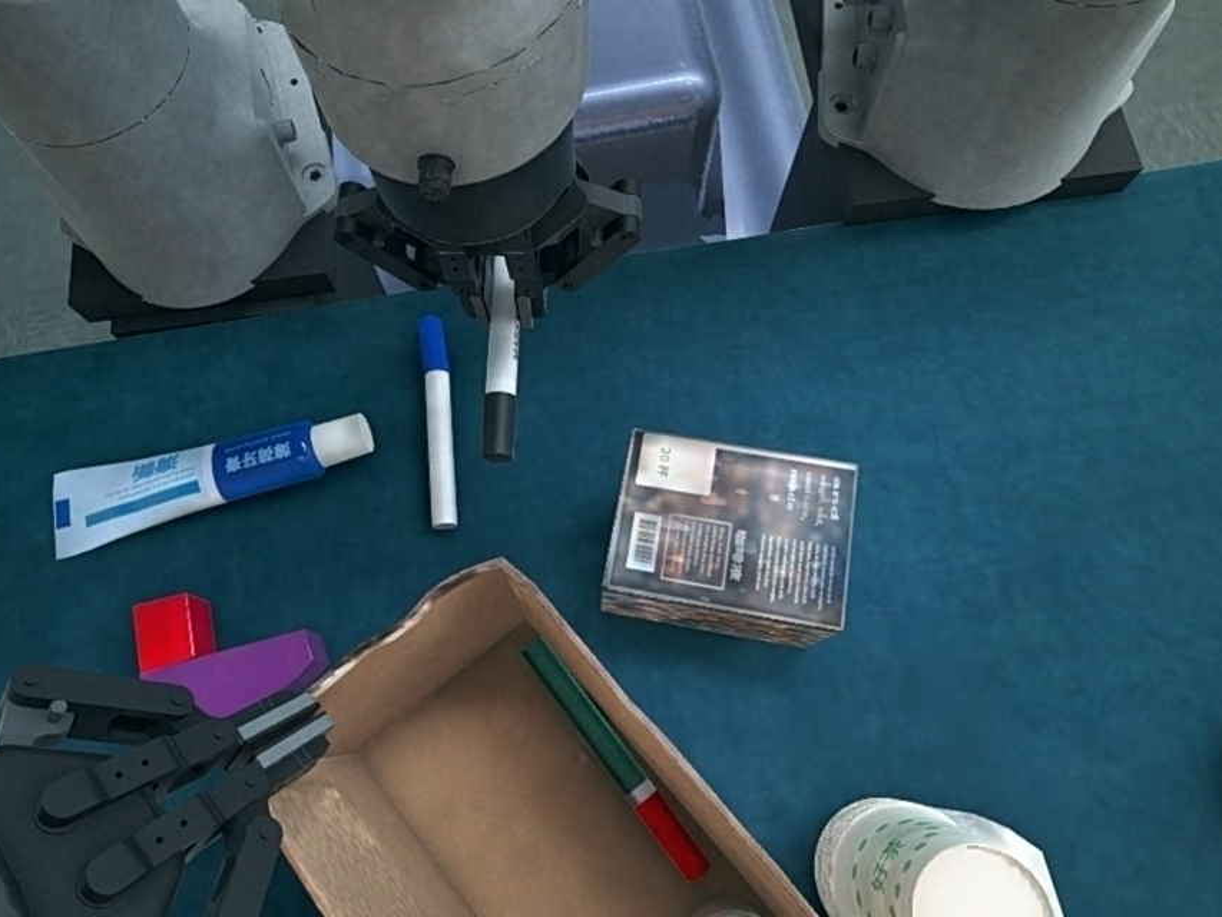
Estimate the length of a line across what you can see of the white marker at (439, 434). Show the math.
Real size ~ 9.9 cm
Edges: (437, 369), (444, 528)
Size in the image = sqrt((444 - 437)**2 + (528 - 369)**2) = 159 px
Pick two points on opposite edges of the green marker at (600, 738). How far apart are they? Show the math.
Real size ~ 9.8 cm
Edges: (531, 643), (645, 799)
Size in the image = sqrt((645 - 531)**2 + (799 - 643)**2) = 193 px
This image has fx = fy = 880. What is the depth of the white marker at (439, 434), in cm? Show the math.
Depth = focal length * real size / size in the image = 880 * 9.9 / 159 = 54.8 cm
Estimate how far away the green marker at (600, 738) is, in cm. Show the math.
Depth = focal length * real size / size in the image = 880 * 9.8 / 193 = 44.7 cm
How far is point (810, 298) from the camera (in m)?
0.549
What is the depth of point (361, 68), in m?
0.226
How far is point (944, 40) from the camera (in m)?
0.466
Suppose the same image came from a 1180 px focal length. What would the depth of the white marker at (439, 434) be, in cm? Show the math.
Depth = focal length * real size / size in the image = 1180 * 9.9 / 159 = 73.5 cm
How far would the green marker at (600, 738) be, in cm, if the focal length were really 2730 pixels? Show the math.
Depth = focal length * real size / size in the image = 2730 * 9.8 / 193 = 138.6 cm
